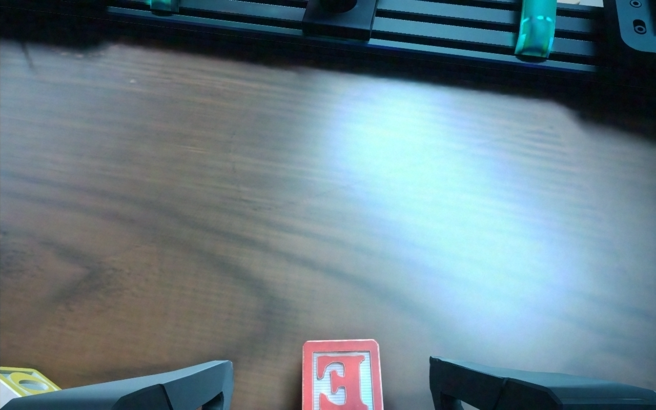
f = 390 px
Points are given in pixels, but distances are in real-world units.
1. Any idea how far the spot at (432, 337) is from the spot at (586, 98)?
0.17 m.
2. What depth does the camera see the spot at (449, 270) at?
0.20 m.
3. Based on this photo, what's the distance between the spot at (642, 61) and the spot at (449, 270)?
0.15 m.
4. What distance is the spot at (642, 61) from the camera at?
0.20 m.
